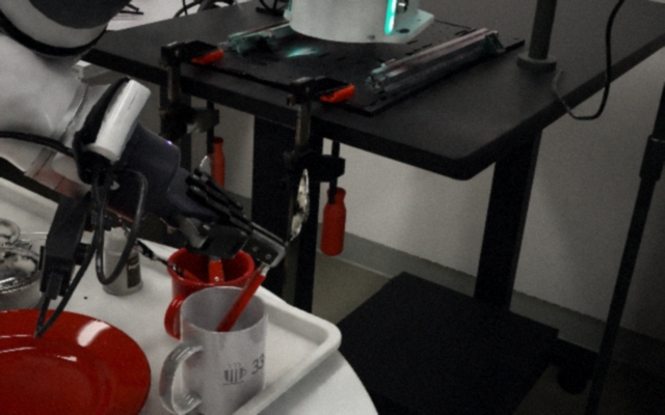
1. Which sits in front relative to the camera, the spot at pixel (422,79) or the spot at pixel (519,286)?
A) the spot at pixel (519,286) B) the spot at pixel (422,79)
B)
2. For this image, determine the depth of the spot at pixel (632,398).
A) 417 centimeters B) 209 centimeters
B)
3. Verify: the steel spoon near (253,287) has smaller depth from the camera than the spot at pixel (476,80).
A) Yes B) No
A)
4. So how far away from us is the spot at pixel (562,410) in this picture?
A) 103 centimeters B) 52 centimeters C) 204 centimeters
C)
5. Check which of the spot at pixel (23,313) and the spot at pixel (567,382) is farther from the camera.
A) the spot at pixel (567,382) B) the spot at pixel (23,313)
A)
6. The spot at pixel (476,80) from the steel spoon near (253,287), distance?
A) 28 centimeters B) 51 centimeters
B)
